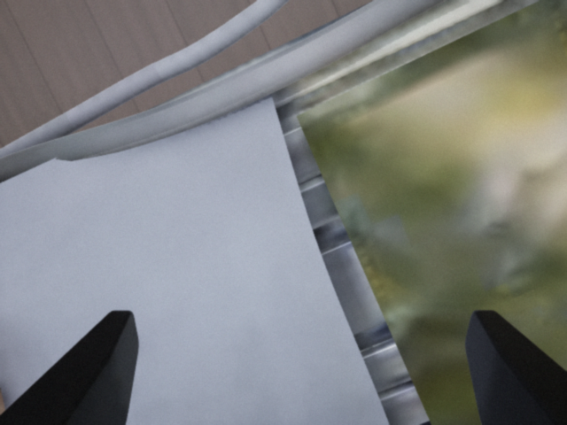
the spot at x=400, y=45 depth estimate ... 0.18 m
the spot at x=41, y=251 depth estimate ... 0.19 m
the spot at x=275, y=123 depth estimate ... 0.18 m
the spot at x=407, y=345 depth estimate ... 0.20 m
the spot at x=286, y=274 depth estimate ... 0.19 m
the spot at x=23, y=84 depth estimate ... 0.94 m
